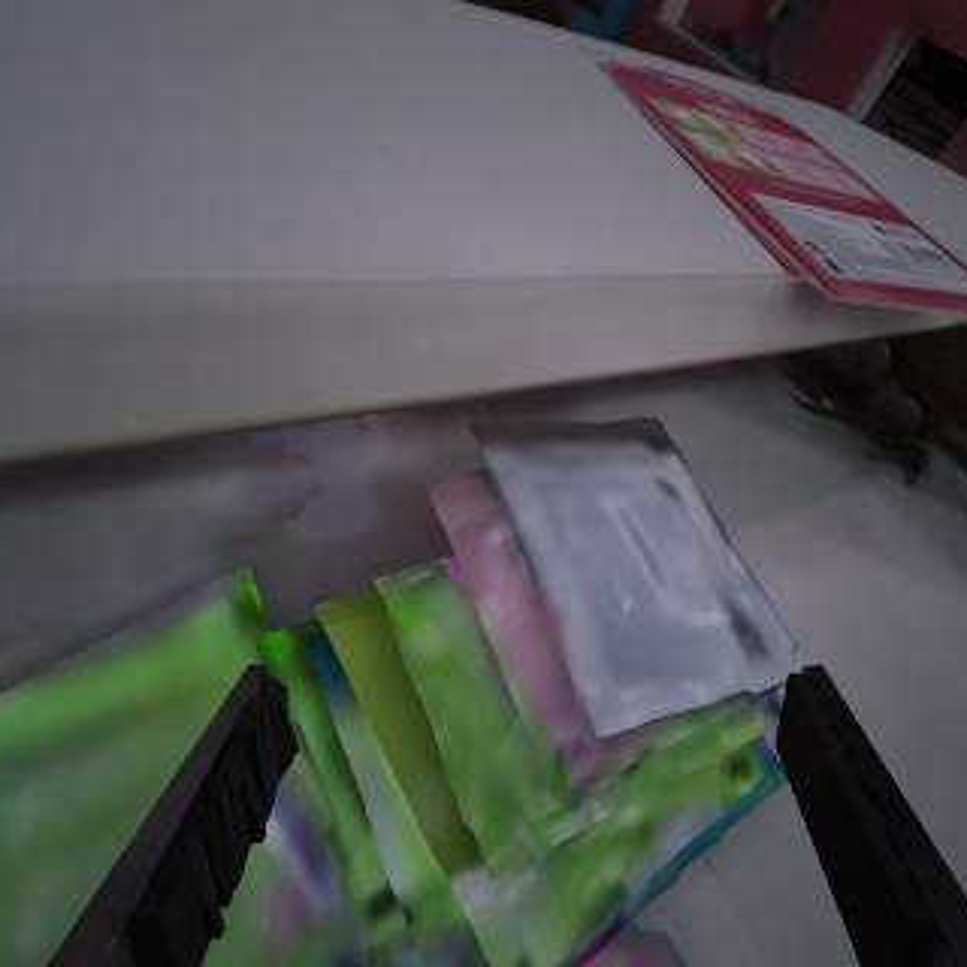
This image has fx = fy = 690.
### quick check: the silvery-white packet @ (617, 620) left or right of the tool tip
Right.

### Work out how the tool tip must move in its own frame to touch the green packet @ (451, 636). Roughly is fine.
2 cm to the left; 2 cm down; 5 cm forward.

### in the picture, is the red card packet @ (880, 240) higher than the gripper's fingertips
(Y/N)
Y.

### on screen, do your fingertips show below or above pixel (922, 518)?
Below.

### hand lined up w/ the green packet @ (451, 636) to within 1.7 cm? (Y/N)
N.

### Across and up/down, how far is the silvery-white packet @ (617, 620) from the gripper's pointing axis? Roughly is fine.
2 cm to the right; 2 cm down.

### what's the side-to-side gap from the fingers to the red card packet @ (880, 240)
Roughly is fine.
14 cm to the right.

